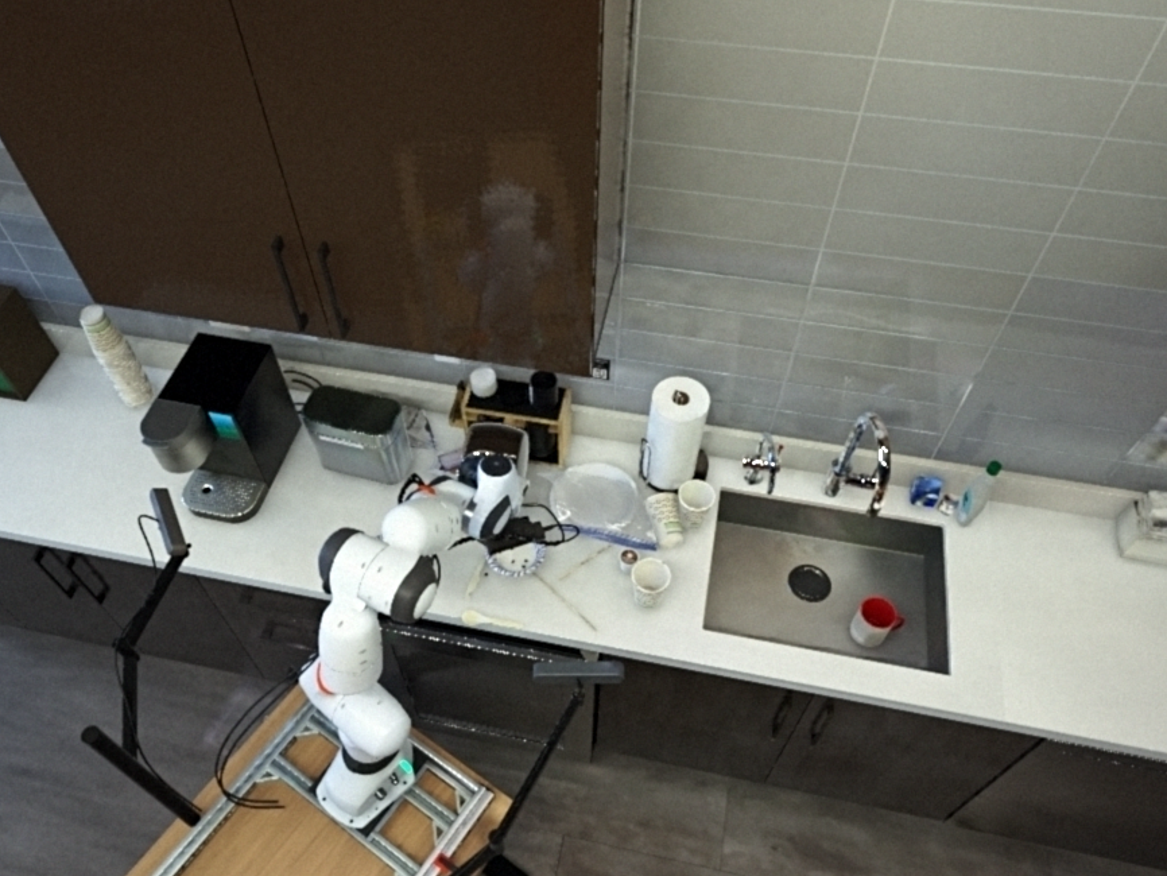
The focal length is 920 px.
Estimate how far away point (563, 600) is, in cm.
221.0
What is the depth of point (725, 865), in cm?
265.0
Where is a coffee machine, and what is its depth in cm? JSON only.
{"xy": [217, 431], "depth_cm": 224.5}
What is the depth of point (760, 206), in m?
1.817
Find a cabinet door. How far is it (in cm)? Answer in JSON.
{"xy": [926, 764], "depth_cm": 230.7}
